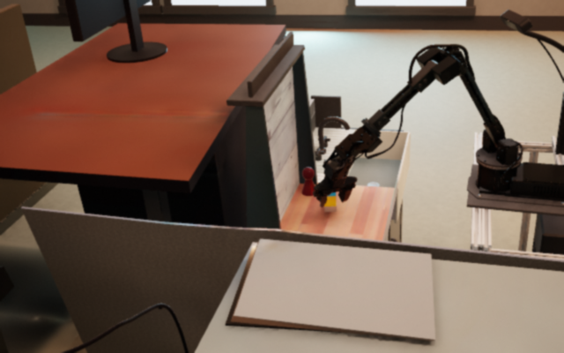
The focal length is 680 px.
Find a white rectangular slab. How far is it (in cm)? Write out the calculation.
Pixel: (279, 288)
Edge pixels: (239, 281), (433, 296)
Size in the image = √((433 − 239)² + (296 − 281)²) = 195 px
True size ≈ 30.7 cm
Distance = focal length × true size ÷ size in the image = 680 × 30.7 ÷ 195 = 107.1 cm
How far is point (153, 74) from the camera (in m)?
2.049
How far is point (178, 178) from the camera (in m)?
1.440
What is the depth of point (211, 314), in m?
1.441
